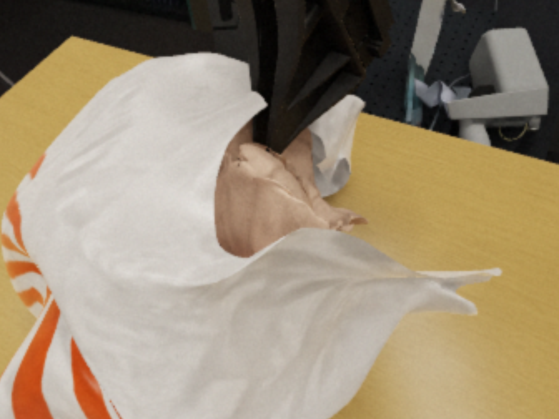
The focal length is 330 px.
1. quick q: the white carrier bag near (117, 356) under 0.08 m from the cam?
No.
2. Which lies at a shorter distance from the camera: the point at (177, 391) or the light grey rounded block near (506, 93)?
The point at (177, 391).
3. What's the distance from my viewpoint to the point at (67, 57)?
0.625 m.
